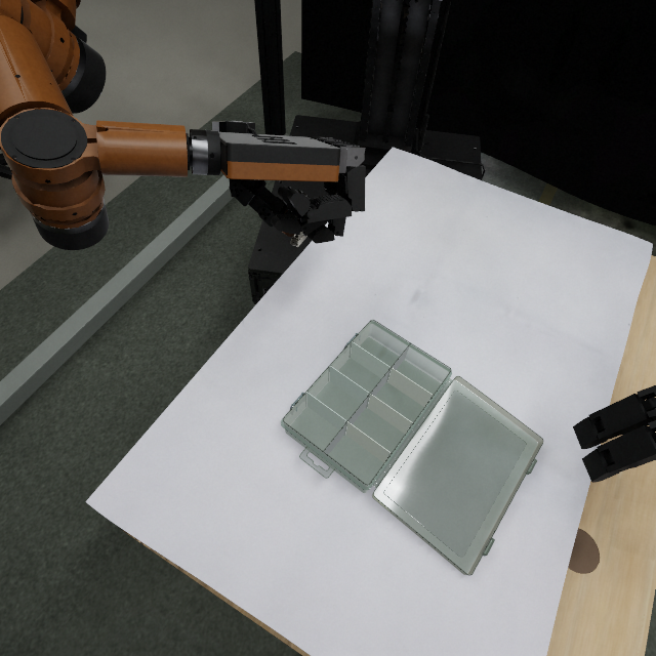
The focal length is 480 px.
Query: Straight-line distance, the clear compartment organizer box seen at (371, 420) to pixel (330, 506)? [metres]
Result: 0.12 meters
Query: Depth reading at the clear compartment organizer box seen at (371, 420)? [metres]
Result: 0.62 meters
Query: how far away is pixel (207, 223) from pixel (62, 551)
[metres]
Result: 1.09 meters
Query: Of pixel (207, 223) and pixel (397, 198), which sits deeper in the scene?
Result: pixel (207, 223)
Query: how far away is pixel (150, 282) from pixel (182, 496)
[metres]
Result: 1.13 meters
Query: How far apart are pixel (609, 429) and pixel (397, 198) in real space, point to point? [metres]
Result: 0.54 meters
Query: How far off is pixel (182, 496) from whoever took this picture? [metres]
Result: 0.56 meters
